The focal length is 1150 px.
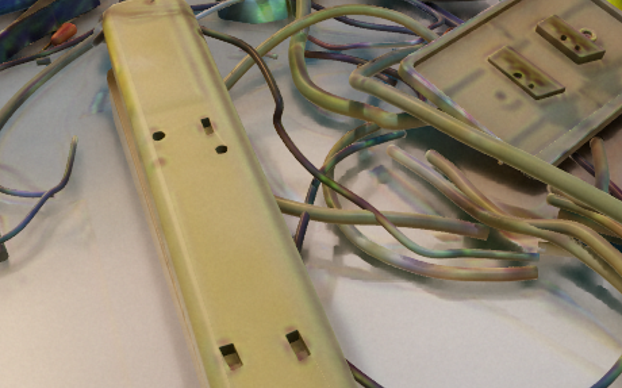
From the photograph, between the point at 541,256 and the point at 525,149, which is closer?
the point at 541,256

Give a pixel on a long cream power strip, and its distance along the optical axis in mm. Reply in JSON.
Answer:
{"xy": [160, 88], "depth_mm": 410}

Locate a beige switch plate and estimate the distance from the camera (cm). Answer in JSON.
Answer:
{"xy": [596, 56], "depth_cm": 46.8}

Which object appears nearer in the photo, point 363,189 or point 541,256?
point 541,256

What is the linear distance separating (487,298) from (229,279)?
3.89 inches

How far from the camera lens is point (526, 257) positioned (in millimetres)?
380

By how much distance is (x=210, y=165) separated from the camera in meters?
0.368

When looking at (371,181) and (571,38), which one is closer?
(371,181)

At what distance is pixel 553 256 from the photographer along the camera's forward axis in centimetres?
39.4

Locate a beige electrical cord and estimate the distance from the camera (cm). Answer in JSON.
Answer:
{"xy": [23, 96], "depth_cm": 50.5}

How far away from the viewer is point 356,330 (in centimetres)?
36.9

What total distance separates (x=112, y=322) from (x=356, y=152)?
12.8 centimetres

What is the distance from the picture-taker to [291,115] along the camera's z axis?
0.485m

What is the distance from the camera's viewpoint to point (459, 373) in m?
0.349

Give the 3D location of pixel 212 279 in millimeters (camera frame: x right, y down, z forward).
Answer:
(-27, 24, 323)

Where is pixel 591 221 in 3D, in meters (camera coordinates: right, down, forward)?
(0.094, 0.009, 0.382)

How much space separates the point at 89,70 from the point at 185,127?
15.9 centimetres

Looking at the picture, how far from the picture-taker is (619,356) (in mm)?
350

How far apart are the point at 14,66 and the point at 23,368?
212 mm

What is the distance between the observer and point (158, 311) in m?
0.384
